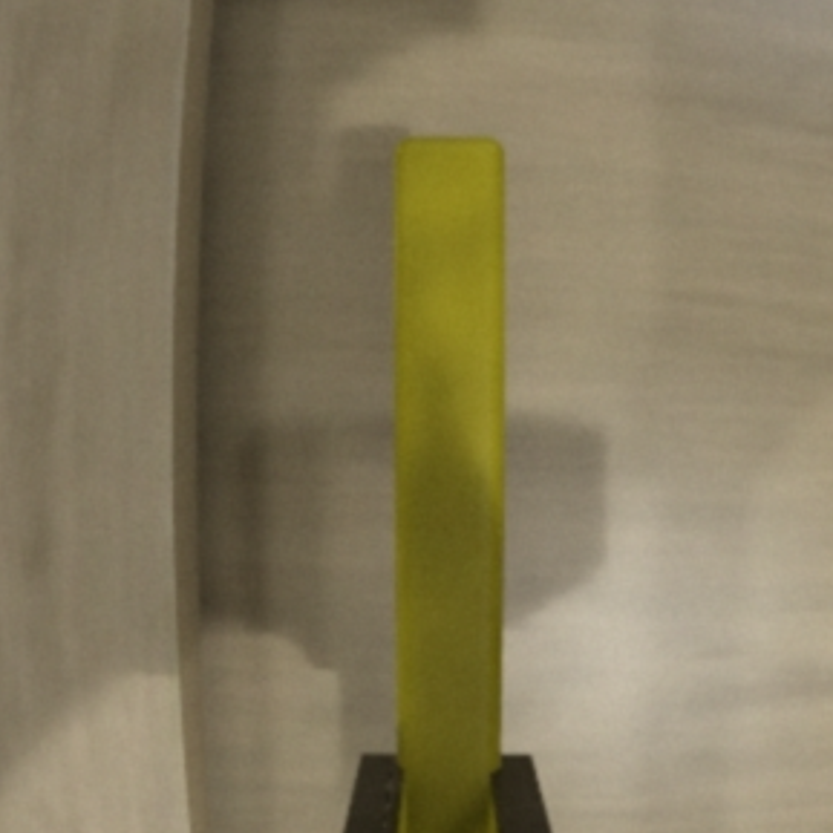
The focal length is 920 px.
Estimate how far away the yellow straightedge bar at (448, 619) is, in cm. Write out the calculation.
Actual span ≈ 1.5 cm
Edge pixels: (394, 619), (503, 619)
Apparent span = 503 − 394 = 109 px
Depth = focal length × actual span / apparent span = 920 × 1.5 / 109 = 12.7 cm
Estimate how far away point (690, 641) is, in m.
0.192
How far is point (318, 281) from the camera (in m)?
0.184
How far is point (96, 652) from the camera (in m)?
0.173
